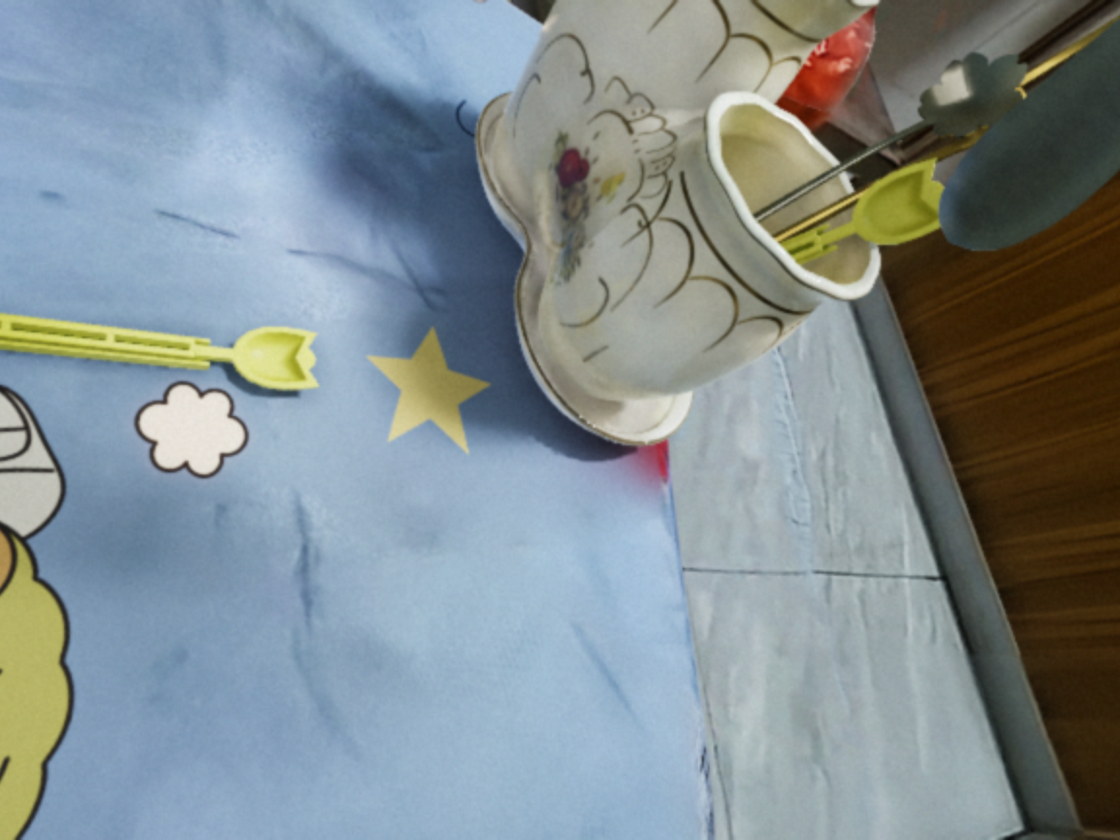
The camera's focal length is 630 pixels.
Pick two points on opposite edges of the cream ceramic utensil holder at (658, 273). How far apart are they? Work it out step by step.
Actual size ≈ 14.0 cm
Edges: (507, 200), (840, 200)
Apparent size = 840 - 507 = 333 px
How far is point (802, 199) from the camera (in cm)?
24.5
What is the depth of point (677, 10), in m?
0.21
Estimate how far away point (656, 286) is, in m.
0.22
